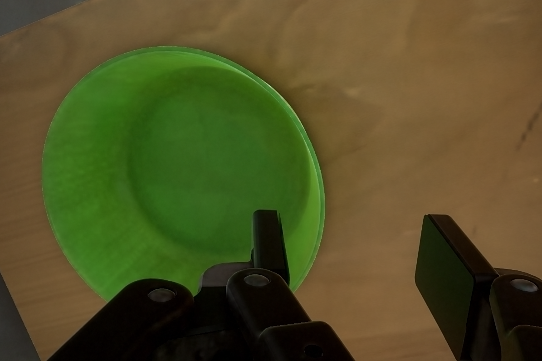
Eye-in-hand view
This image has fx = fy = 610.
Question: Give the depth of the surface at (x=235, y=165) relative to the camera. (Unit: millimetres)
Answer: 283

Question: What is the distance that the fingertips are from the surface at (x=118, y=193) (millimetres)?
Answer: 156

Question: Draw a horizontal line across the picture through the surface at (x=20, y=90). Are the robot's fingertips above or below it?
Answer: below

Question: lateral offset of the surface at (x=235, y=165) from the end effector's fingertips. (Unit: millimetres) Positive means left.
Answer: +32

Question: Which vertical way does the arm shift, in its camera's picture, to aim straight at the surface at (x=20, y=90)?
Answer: up

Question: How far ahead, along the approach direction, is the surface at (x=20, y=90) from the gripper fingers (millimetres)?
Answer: 149

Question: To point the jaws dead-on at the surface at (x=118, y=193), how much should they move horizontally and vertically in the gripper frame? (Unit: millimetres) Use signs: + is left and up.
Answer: (+88, -32)

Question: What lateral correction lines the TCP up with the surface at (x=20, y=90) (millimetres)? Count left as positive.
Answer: +137

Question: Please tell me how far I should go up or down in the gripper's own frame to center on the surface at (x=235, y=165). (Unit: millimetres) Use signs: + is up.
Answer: -16

